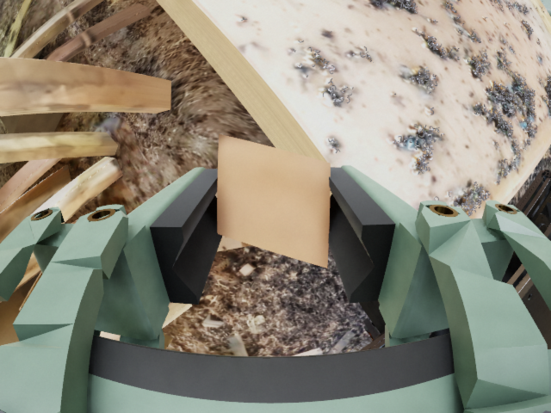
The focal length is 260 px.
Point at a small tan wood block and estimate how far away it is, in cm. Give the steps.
Position in the image: (286, 213)
Opposite edges: (217, 185), (329, 215)
Apparent size = √((329 − 217)² + (215 − 185)²) = 116 px
True size ≈ 3.8 cm
Distance = focal length × true size ÷ apparent size = 260 × 3.8 ÷ 116 = 8.5 cm
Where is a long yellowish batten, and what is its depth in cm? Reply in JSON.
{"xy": [96, 144], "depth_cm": 48.3}
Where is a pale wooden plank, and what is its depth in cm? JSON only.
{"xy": [101, 179], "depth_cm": 49.6}
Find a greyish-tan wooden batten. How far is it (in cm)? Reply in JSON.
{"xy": [44, 38], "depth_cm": 38.6}
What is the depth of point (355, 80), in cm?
14.0
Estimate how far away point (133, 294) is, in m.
0.043
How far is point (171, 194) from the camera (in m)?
0.066
